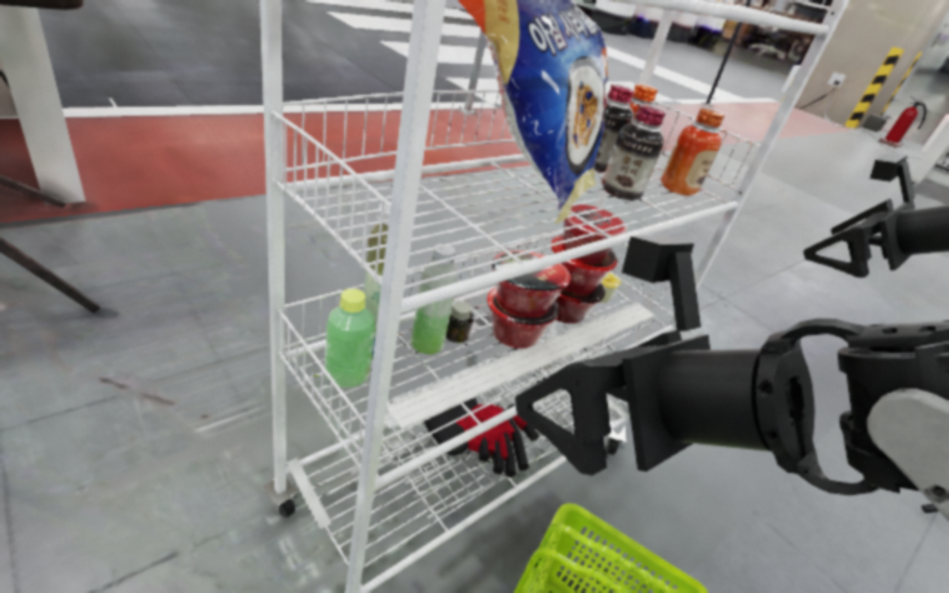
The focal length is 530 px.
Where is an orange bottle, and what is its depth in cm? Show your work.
Pixel: (703, 138)
Endpoints: (677, 193), (705, 126)
Apparent size = sqrt((705 - 677)^2 + (193 - 126)^2) = 73 px
True size ≈ 10.9 cm
Depth = focal length * true size / apparent size = 530 * 10.9 / 73 = 79.1 cm
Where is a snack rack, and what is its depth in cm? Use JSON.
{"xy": [415, 89], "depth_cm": 35.1}
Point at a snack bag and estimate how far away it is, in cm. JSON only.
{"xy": [565, 65], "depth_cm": 59.0}
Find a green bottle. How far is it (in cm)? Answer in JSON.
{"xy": [350, 346], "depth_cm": 68.6}
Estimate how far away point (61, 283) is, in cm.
118.2
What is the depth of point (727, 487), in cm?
122.3
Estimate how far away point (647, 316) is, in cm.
102.8
